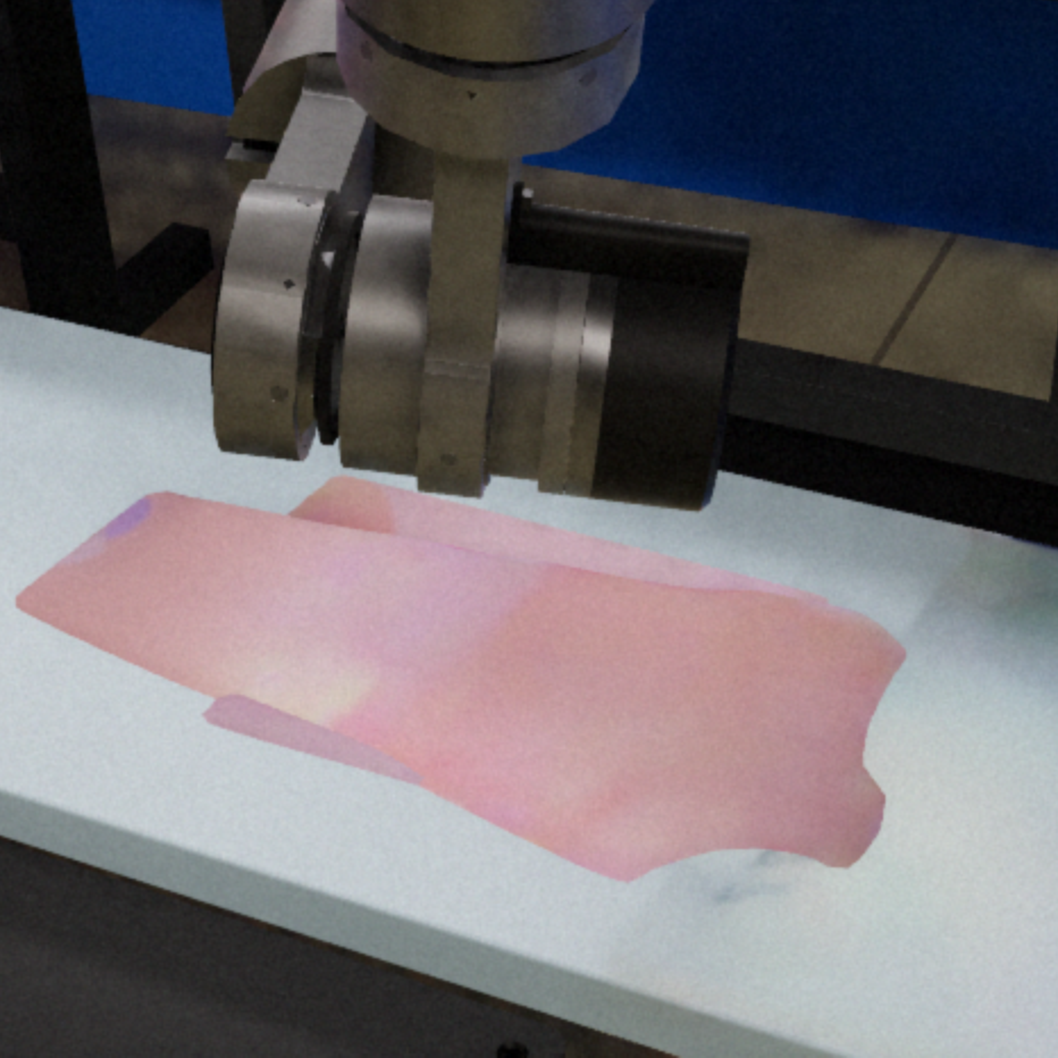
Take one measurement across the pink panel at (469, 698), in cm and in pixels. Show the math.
Real span ≈ 35.3 cm
Endpoints: (59, 629), (864, 765)
Span in the image = √((864 - 59)² + (765 - 629)²) = 816 px
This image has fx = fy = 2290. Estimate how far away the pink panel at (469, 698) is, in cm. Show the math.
Depth = focal length · real span / span in the image = 2290 · 35.3 / 816 = 99.1 cm
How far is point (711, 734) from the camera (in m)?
0.926
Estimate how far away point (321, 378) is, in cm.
49.8
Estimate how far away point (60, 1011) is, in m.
0.936
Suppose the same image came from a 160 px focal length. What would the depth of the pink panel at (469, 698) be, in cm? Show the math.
Depth = focal length · real span / span in the image = 160 · 35.3 / 816 = 6.9 cm
